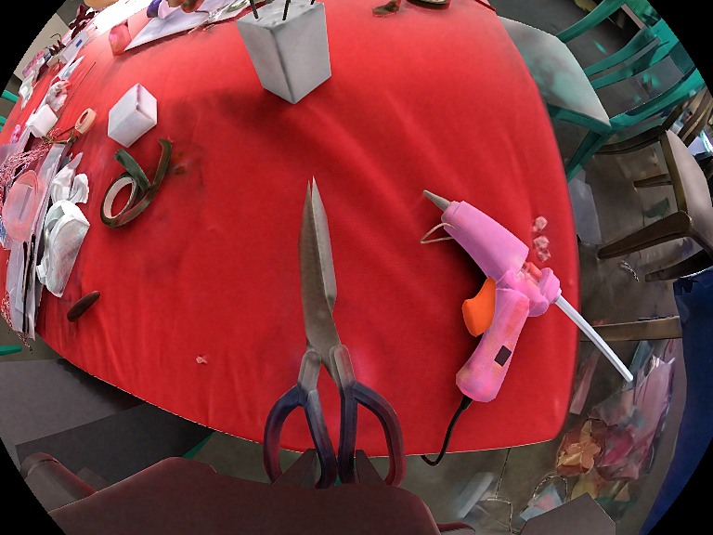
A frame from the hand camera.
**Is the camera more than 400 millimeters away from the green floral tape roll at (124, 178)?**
No.

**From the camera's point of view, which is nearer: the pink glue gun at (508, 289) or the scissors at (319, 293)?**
scissors

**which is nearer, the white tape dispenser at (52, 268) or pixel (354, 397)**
pixel (354, 397)

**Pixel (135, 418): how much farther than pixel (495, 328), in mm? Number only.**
50

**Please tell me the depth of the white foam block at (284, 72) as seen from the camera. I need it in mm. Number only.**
168

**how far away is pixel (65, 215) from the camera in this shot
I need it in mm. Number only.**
161

